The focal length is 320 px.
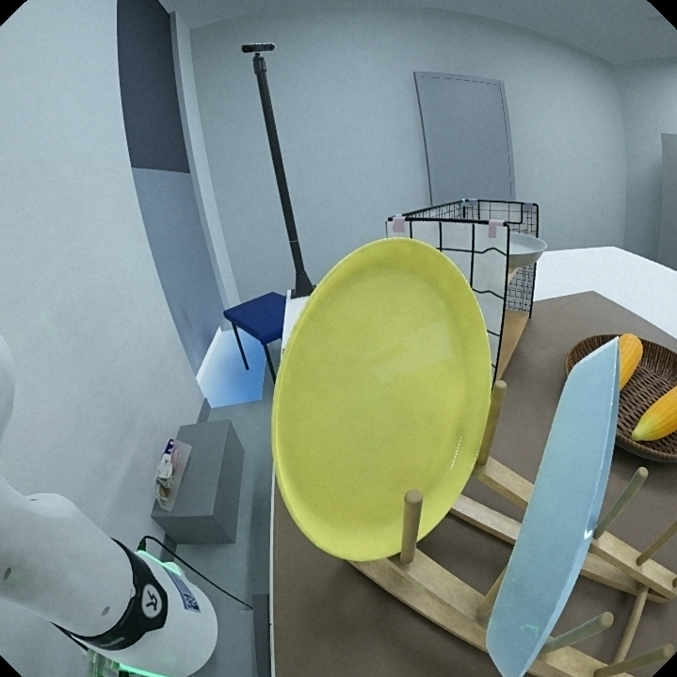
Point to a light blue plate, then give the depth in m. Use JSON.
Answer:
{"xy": [559, 529], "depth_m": 0.062}

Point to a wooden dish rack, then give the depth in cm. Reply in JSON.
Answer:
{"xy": [611, 566], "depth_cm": 14.4}

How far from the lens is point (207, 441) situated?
1.164 m

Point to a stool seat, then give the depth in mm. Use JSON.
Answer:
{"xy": [265, 323], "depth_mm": 1588}

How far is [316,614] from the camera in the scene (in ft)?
0.613

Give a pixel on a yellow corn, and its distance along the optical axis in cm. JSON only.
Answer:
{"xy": [656, 424], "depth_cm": 21.6}

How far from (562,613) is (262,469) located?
1.289 metres

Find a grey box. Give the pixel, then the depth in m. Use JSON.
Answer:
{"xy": [208, 471], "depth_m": 1.018}

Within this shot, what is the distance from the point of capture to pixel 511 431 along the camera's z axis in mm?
328

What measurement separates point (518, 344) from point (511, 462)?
0.265 meters

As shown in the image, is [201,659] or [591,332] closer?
[201,659]

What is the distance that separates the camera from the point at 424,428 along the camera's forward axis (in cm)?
19.9

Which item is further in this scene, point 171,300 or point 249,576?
point 171,300

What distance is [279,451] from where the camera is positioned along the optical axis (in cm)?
12.6

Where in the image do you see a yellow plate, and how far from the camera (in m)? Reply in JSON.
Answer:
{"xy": [415, 347], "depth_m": 0.192}

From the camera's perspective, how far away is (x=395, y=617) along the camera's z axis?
177 mm

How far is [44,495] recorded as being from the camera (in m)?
0.152

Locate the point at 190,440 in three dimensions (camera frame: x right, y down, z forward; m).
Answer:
(-0.615, 0.422, 1.176)

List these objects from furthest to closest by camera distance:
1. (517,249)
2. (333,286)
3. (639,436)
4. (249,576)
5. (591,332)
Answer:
(249,576) → (591,332) → (517,249) → (639,436) → (333,286)

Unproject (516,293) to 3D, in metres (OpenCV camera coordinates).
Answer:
(0.358, -0.091, 0.566)

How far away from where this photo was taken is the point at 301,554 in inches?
9.49

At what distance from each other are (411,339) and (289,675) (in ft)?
0.878

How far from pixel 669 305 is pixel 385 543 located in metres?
0.934
